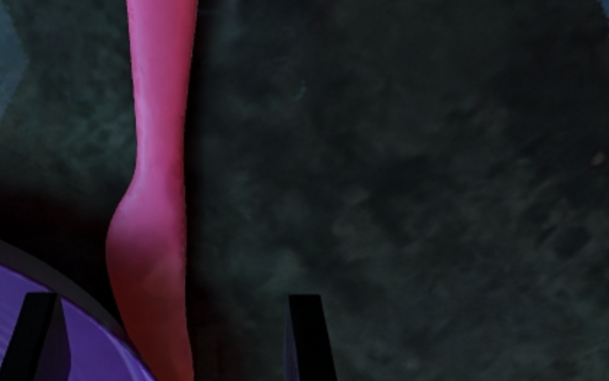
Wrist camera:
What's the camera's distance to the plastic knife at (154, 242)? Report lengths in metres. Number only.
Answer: 0.184
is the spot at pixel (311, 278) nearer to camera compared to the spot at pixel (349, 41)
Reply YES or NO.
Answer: NO
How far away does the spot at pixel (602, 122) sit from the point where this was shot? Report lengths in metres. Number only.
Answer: 0.186
